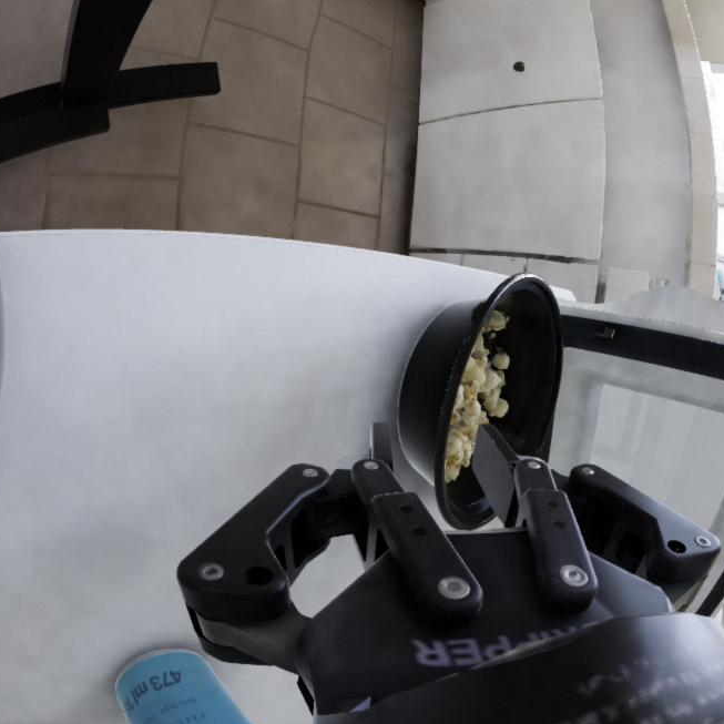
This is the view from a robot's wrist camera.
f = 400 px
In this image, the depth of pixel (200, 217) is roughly eighty-three centimetres.
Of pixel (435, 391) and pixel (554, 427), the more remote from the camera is pixel (554, 427).
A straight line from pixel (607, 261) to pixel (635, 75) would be fifty-one centimetres long.
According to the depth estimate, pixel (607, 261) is seventy-nine centimetres from the camera.
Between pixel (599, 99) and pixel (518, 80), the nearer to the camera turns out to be pixel (599, 99).
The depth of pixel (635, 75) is sixty-three centimetres.
